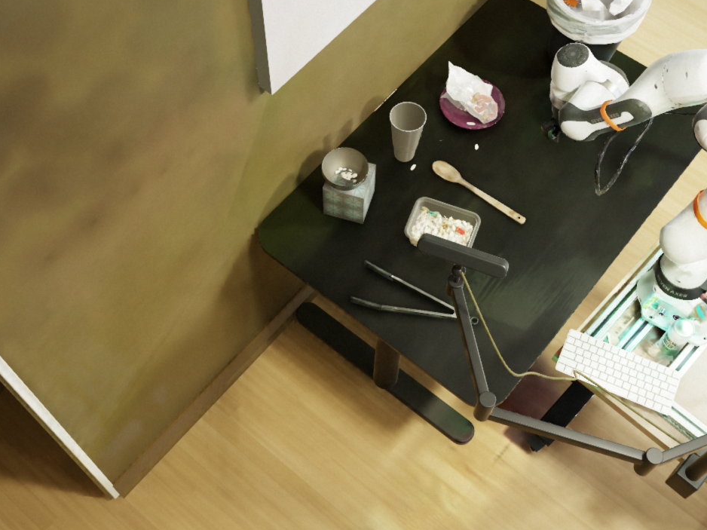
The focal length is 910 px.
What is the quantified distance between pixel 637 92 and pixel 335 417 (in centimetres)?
151.5

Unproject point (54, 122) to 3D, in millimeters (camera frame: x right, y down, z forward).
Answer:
(-513, -244, 1551)

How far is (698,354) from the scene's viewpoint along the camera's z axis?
86.45 inches

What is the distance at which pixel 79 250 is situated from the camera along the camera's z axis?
1.844 m

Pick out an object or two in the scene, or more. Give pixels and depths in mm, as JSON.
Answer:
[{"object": "wooden spoon", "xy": [452, 173], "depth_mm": 2538}, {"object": "clear container", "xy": [465, 215], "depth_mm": 2416}, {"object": "white keyboard", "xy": [632, 378], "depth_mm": 2159}, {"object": "tall grey cup", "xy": [411, 128], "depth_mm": 2523}]

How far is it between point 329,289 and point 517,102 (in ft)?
2.705

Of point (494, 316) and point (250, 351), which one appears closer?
point (494, 316)

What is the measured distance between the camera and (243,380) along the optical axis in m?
2.991

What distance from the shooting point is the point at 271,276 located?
2.771m

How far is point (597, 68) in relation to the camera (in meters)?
2.010

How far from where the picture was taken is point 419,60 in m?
2.700

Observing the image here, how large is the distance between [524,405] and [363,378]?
53.4 centimetres

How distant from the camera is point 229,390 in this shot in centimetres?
297.3

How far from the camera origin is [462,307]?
1.737m

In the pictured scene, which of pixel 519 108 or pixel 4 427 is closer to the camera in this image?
pixel 519 108

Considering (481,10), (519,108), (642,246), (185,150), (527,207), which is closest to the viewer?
(185,150)

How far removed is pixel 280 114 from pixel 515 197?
722 millimetres

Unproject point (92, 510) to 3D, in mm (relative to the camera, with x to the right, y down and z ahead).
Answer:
(-805, 755, 2785)
